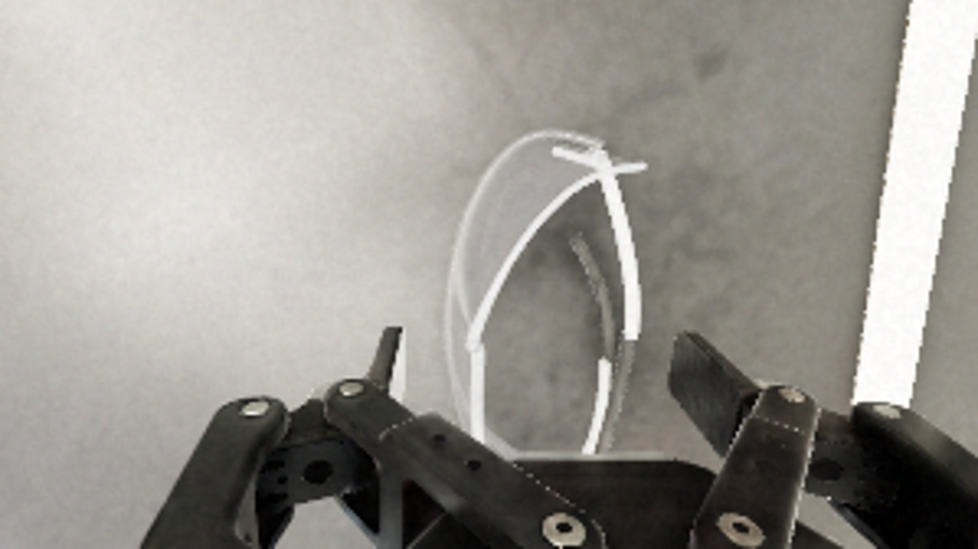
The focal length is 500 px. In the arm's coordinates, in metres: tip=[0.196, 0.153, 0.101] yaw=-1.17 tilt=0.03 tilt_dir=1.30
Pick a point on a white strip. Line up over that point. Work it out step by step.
White strip: at (930, 86)
Spot straight below the gripper: (523, 304)
Offset right in the image ≈ 0.139 m
Offset up in the image ≈ 0.090 m
Image right, in the arm's axes = (cos(yaw), sin(yaw)) = (cos(-1.17), sin(-1.17)) = (0.390, -0.921)
Image up, in the arm's axes = (-sin(yaw), cos(yaw)) = (0.921, 0.390)
Move = offset right × image right + offset up × image up = 0.139 × (0.390, -0.921) + 0.090 × (0.921, 0.390) = (0.137, -0.093) m
Target = tip + move = (0.196, 0.153) + (0.137, -0.093) = (0.333, 0.060) m
Length of the move = √(0.137² + (-0.093)²) = 0.166 m
Already lined up (within 0.02 m)? 0.166 ≥ 0.02, so no
